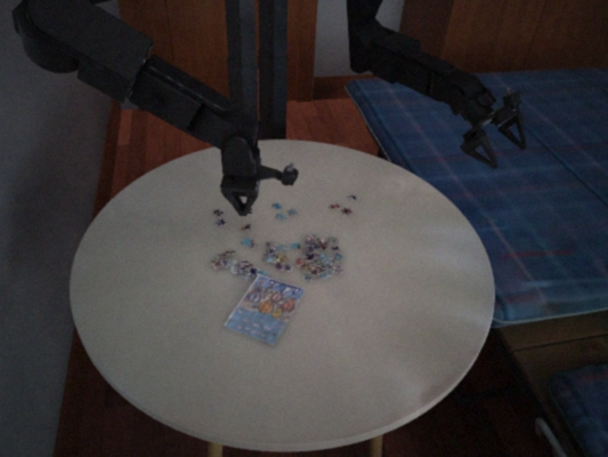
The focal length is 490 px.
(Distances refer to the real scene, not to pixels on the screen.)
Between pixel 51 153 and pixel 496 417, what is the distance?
1604 mm

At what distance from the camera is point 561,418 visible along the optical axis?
0.941m

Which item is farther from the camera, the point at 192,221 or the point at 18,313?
the point at 18,313

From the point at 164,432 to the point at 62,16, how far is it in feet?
3.875

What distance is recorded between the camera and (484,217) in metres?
1.254

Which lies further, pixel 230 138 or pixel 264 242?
pixel 264 242

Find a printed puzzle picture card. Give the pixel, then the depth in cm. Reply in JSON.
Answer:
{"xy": [265, 303], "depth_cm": 85.7}

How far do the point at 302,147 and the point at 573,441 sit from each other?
0.855 meters

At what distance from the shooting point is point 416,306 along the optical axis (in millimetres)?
871

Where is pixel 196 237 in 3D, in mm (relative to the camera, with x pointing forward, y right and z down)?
(981, -214, 17)

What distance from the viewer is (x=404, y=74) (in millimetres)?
1182

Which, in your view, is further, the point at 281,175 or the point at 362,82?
the point at 362,82

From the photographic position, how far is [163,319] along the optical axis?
32.51 inches

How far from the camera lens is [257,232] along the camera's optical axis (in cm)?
99.9

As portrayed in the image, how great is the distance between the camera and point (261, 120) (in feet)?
4.697

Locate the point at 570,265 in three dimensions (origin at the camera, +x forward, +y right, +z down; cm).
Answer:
(113.9, 62.3, 8.7)

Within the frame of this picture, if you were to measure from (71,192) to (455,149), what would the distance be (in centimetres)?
127.6

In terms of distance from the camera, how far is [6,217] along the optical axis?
43.97 inches
